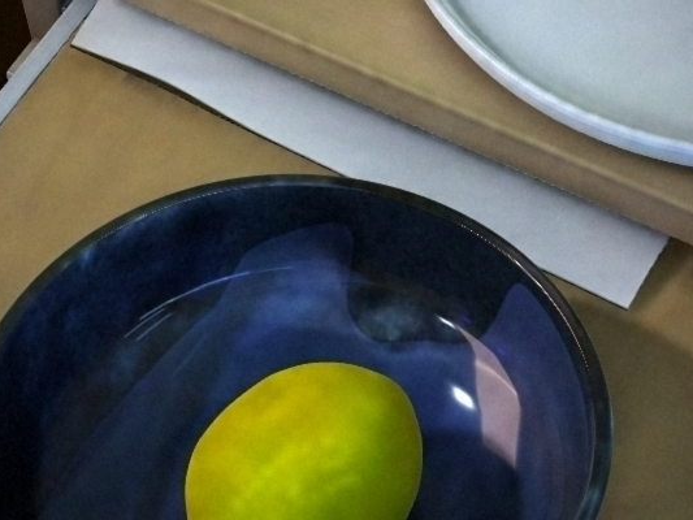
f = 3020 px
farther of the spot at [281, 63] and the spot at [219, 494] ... spot at [281, 63]
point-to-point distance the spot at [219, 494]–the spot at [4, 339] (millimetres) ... 84
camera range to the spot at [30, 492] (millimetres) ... 915
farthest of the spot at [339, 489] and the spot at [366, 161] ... spot at [366, 161]
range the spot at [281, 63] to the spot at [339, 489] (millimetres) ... 198
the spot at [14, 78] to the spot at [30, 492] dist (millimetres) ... 187
